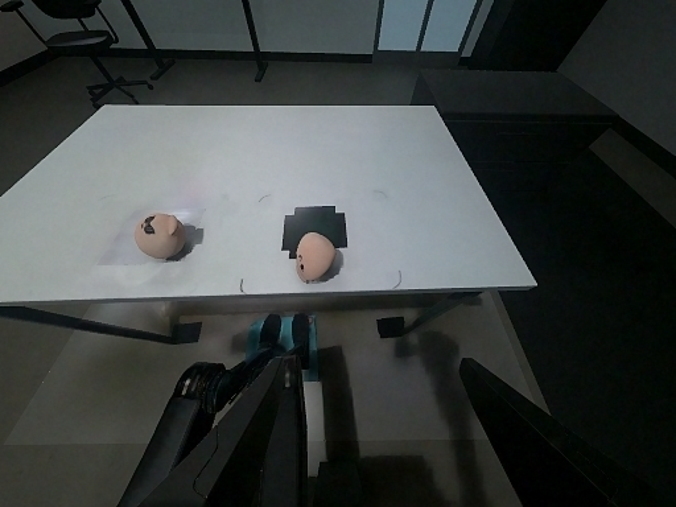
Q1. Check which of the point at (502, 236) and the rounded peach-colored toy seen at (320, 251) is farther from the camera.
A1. the point at (502, 236)

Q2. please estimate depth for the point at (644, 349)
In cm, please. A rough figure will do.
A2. 106 cm

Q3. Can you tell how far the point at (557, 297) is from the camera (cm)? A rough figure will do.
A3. 120 cm

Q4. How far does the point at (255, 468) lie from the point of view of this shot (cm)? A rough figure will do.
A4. 7 cm

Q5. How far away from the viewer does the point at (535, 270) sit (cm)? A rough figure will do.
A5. 129 cm

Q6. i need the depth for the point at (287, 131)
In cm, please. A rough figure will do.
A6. 72 cm

